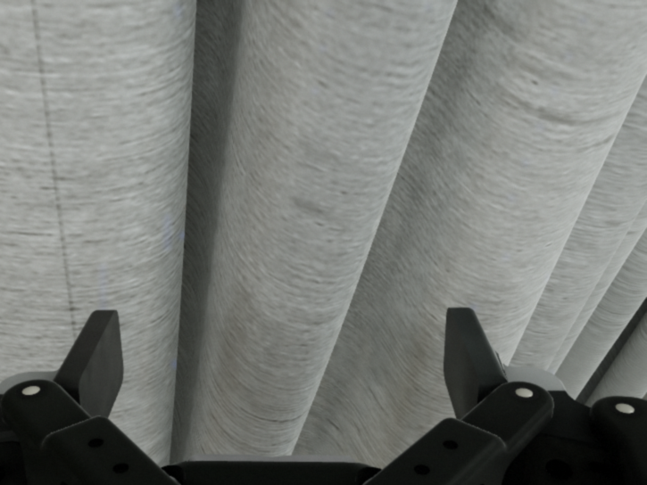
Pick whichever of the spot at pixel (240, 407) and the spot at pixel (376, 367) is closer to the fingertips.
The spot at pixel (240, 407).
How far across, left or right, is the spot at pixel (498, 78) from the jaws?
Right: 0.071 meters.
tcp to the spot at pixel (498, 78) along the approach axis, how far
0.070 meters.
From the gripper's perspective, how far above or below its aim is the spot at pixel (498, 78)?
Up: 0.057 meters.
